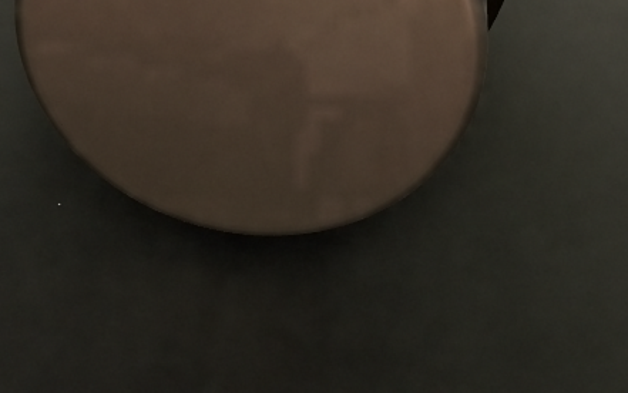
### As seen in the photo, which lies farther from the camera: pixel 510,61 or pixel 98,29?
Comparing how far pixel 510,61 and pixel 98,29 are from the camera, the farther is pixel 510,61.

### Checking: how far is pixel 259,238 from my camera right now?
Pixel 259,238 appears at a camera distance of 15.9 centimetres.

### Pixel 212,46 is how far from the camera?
The distance between the lens and pixel 212,46 is 13.4 centimetres.

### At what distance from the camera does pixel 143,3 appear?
From the lens, pixel 143,3 is about 13.1 centimetres away.

